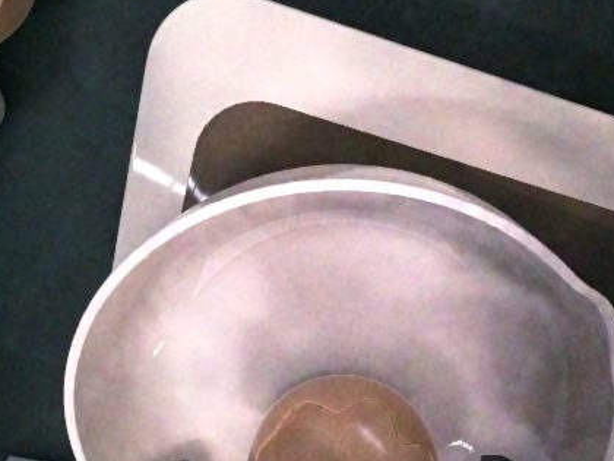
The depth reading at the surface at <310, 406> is 14.6 cm.
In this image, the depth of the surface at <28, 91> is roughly 16.2 cm.
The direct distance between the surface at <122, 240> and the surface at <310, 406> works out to 6.3 cm.
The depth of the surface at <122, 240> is 14.1 cm.
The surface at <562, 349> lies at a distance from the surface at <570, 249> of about 2.4 cm.
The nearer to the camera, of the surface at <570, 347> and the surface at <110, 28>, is the surface at <570, 347>.
